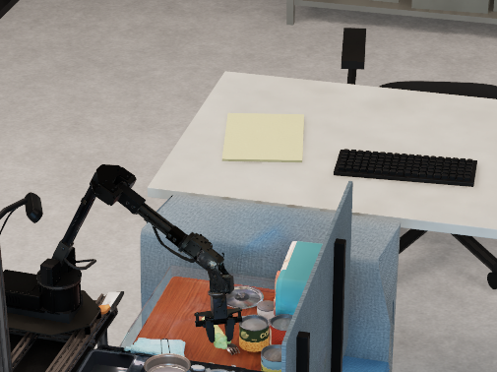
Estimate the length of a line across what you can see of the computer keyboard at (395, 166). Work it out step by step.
Physical size ≈ 35.7 cm
Edge pixels: (336, 161), (475, 173)
Apparent size = sqrt((475 - 336)^2 + (173 - 161)^2) = 140 px
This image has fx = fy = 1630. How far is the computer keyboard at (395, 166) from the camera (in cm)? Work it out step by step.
Depth = focal length * physical size / apparent size = 1630 * 35.7 / 140 = 415.7 cm
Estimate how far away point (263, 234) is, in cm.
384.1
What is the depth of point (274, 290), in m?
3.775
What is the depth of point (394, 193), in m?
4.118
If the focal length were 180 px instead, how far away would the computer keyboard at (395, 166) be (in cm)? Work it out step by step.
Depth = focal length * physical size / apparent size = 180 * 35.7 / 140 = 45.9 cm
